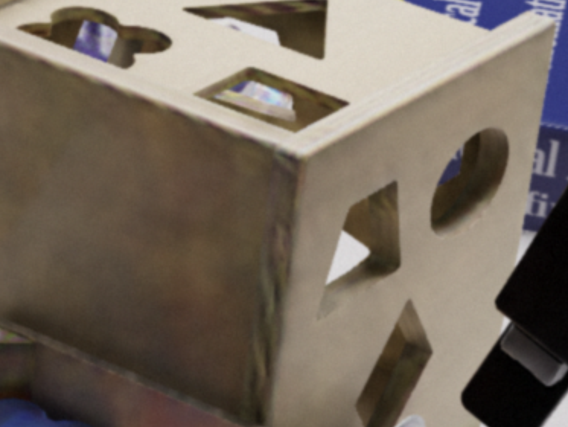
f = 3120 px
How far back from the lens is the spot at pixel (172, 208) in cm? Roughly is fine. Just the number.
83

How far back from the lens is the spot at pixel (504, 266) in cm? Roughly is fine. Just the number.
94

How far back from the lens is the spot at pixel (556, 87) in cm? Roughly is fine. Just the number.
112

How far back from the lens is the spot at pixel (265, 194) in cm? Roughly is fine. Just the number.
82

